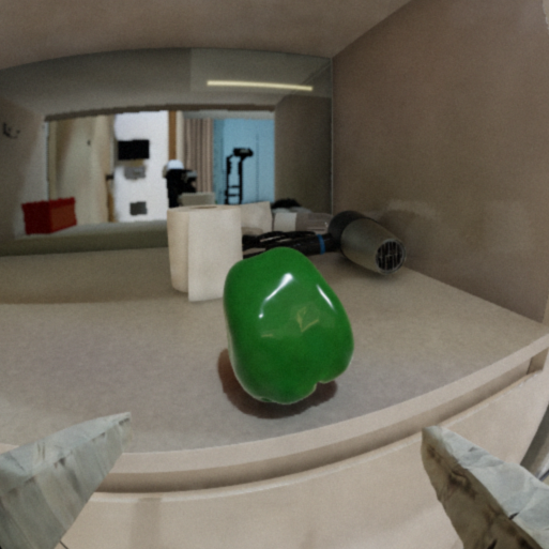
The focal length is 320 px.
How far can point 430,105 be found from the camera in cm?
35.3

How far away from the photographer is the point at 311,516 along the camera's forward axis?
0.194 metres

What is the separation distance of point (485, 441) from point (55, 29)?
834 millimetres

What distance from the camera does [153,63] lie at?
52.8cm

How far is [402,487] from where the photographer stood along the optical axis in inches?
8.42

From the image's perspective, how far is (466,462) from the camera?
0.061 metres

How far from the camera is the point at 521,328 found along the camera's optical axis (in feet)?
0.791

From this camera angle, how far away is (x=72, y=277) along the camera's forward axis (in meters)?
0.433

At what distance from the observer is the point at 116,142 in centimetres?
56.0

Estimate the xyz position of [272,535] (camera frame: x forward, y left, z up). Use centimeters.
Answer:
(19.1, 0.7, -20.1)

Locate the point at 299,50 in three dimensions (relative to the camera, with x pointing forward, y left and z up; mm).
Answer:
(573, -45, 479)

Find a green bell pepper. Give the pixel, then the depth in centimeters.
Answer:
(277, 361), 15.3 centimeters

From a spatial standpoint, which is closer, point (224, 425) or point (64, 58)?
point (224, 425)

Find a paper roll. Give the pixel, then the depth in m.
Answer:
(194, 231), 0.351 m

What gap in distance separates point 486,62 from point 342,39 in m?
0.358

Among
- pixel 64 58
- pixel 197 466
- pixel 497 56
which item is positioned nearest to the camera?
pixel 197 466

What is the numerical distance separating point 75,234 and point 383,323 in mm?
615

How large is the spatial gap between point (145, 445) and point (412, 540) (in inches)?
13.68

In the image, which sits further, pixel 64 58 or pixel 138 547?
pixel 64 58
